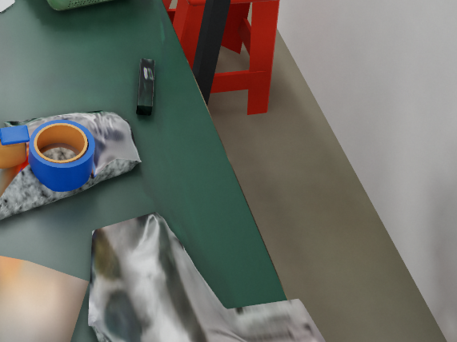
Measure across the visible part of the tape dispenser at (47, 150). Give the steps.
Physical span ≈ 9.9 cm
Opposite edges: (47, 122), (47, 187)
Apparent span = 187 - 122 = 65 px
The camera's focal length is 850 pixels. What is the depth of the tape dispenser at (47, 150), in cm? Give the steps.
Distance = focal length · physical span / apparent span = 850 · 9.9 / 65 = 129.5 cm
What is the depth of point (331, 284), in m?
2.182
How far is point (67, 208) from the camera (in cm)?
128.0
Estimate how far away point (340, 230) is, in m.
2.316
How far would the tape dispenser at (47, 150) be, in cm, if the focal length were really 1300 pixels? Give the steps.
Distance = focal length · physical span / apparent span = 1300 · 9.9 / 65 = 198.0 cm
